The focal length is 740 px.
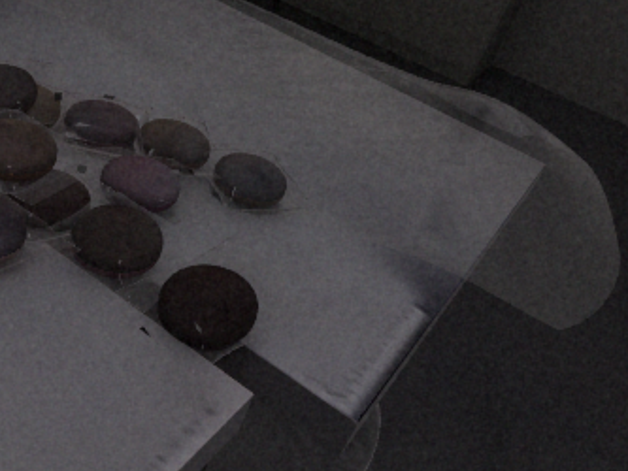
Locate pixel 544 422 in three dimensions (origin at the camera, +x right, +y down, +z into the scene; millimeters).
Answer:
(433, 358, 1482)

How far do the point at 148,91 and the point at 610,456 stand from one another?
1.270m

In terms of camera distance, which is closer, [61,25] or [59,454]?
[59,454]

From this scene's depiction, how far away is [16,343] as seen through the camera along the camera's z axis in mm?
293

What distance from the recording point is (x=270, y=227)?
434 mm

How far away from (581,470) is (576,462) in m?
0.016

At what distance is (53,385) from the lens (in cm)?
28.4

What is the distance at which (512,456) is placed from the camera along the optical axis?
1.377 metres

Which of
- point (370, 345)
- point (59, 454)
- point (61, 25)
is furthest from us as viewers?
point (61, 25)

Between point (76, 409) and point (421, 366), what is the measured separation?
1263 mm

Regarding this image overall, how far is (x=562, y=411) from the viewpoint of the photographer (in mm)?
1530

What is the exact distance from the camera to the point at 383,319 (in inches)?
15.70

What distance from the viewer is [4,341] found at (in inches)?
11.48

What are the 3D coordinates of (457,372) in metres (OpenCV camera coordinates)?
(0.279, 0.270, 1.515)

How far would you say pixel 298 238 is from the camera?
0.434 meters

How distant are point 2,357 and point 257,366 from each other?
11.6 centimetres
